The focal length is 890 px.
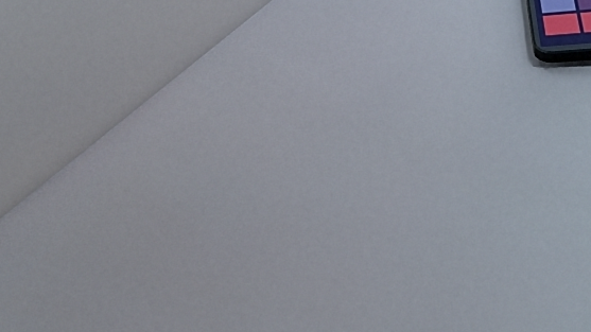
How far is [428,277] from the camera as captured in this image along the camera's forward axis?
425 mm

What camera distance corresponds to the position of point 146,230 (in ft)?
1.564

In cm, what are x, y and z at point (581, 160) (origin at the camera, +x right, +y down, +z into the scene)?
(14.6, -0.3, 45.3)

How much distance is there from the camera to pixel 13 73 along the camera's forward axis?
1.958 feet

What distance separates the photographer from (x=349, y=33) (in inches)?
21.71

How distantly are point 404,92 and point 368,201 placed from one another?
0.262 ft

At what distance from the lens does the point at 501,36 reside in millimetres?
524

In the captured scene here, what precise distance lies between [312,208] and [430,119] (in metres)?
0.085

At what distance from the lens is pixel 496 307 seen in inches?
16.07

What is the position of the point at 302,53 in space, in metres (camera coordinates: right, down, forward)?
(0.005, -0.070, 0.547)

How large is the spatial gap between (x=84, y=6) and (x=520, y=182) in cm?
34.4

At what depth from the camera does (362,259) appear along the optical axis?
0.439 metres

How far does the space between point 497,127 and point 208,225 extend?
163 mm

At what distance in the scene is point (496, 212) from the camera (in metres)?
0.442

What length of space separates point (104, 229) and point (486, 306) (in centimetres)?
20.6

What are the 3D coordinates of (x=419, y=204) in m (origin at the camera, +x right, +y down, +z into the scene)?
(0.063, 0.019, 0.455)

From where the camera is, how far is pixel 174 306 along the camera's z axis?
44.2 cm
